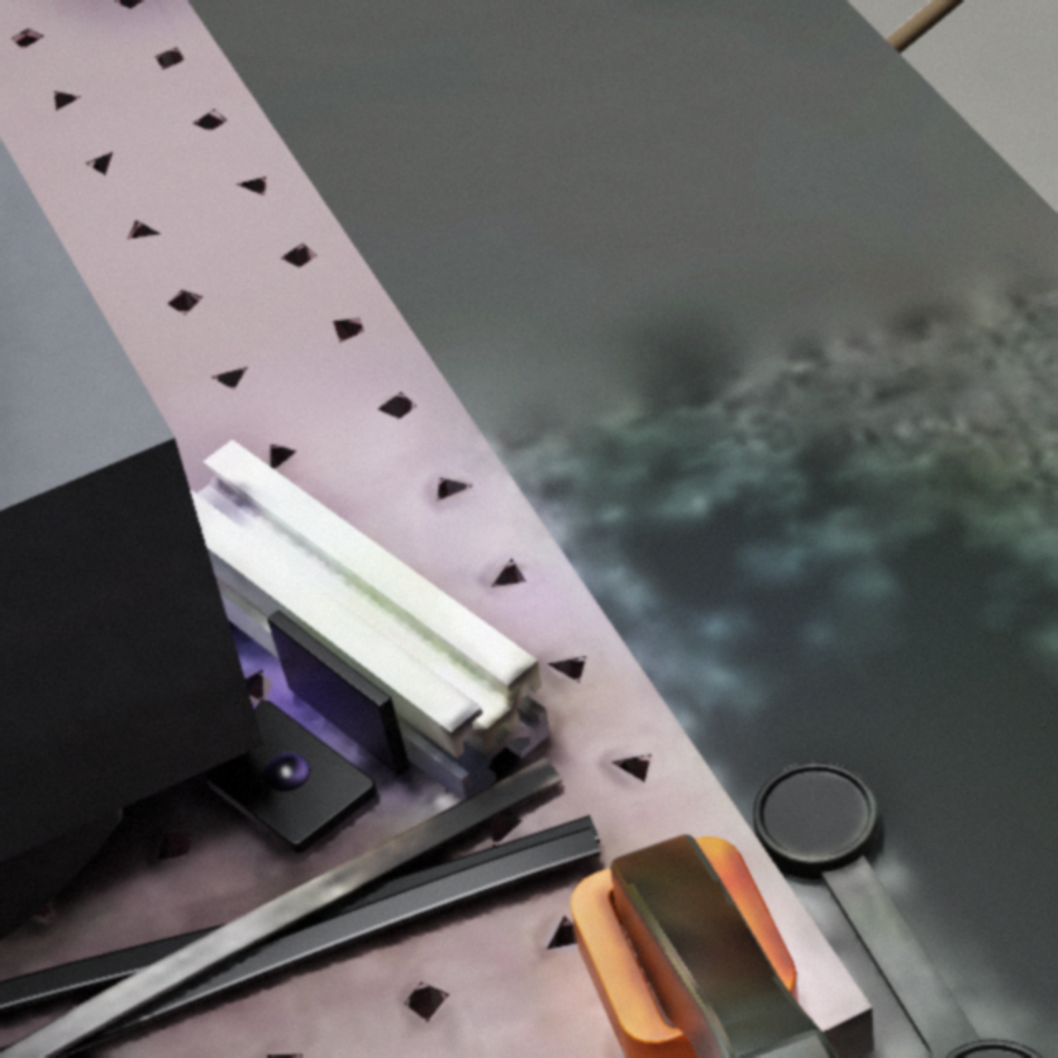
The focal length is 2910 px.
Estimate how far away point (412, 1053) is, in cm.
46.2
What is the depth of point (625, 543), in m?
0.547
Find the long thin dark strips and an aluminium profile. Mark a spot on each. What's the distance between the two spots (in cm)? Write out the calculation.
Long thin dark strips: at (121, 1002), depth ≈ 46.7 cm
Aluminium profile: at (352, 645), depth ≈ 49.3 cm
Gap in the image plane ≈ 6.7 cm
Depth gap = 49.3 - 46.7 = 2.6 cm
Distance = √(gap in the image plane² + depth gap²) = √(6.7² + 2.6²) = 7.2 cm
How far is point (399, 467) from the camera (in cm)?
54.9
